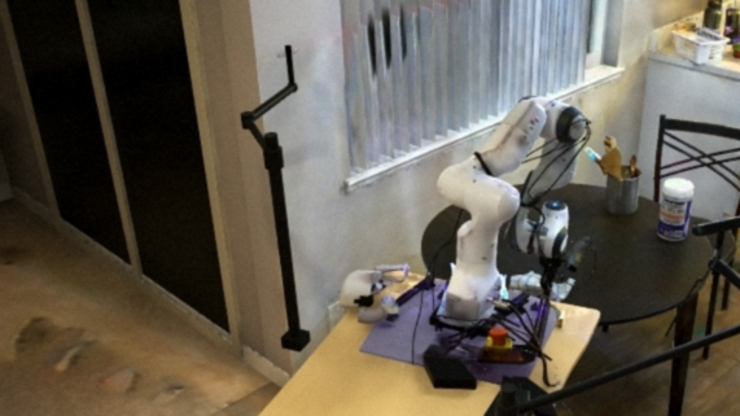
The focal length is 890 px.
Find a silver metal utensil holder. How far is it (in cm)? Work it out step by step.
Position in the image: (618, 200)
Edges: (619, 214), (625, 165)
Apparent size = √((625 − 619)² + (214 − 165)²) = 49 px
Physical size ≈ 20.0 cm
Distance = focal length × physical size / apparent size = 890 × 20.0 / 49 = 363.3 cm
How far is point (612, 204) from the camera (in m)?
3.49
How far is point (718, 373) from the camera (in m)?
3.83
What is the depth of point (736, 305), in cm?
428.6
